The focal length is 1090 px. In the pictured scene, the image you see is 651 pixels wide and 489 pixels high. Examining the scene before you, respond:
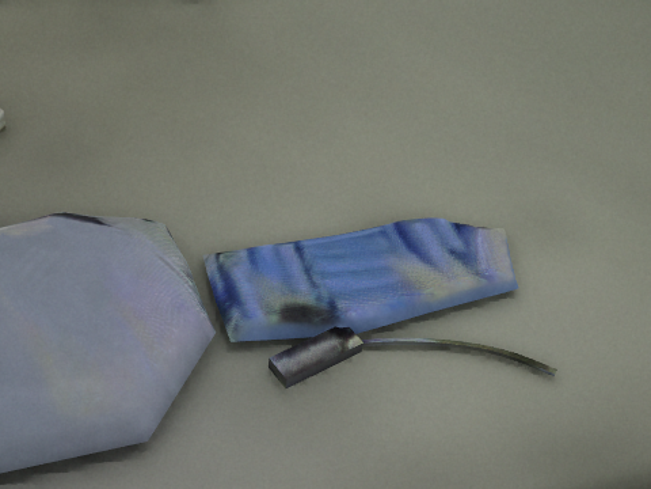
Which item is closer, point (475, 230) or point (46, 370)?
point (46, 370)

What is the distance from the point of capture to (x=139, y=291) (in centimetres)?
70.0

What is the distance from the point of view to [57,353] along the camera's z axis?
66.0cm

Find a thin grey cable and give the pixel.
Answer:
(445, 342)

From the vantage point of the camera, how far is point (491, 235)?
31.84 inches

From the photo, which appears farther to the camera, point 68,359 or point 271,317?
point 271,317

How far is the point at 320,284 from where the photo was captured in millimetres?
758

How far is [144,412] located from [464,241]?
0.900 ft

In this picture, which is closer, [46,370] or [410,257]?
[46,370]

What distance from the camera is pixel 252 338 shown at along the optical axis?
2.395ft

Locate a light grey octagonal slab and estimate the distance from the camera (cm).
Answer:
[30,383], 64.7 cm

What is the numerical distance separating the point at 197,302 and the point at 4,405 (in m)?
0.142

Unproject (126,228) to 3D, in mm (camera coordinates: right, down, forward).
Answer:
(-134, -11, 739)

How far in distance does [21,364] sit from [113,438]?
70 mm

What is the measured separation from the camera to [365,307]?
749 mm

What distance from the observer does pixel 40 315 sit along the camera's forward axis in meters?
0.678

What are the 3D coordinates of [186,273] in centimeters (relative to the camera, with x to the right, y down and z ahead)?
(-9.4, 2.0, 73.9)

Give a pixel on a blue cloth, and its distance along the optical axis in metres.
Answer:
[281,298], 0.745 metres

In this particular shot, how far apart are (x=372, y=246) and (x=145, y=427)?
21.9 cm

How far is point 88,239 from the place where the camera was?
72.5 cm
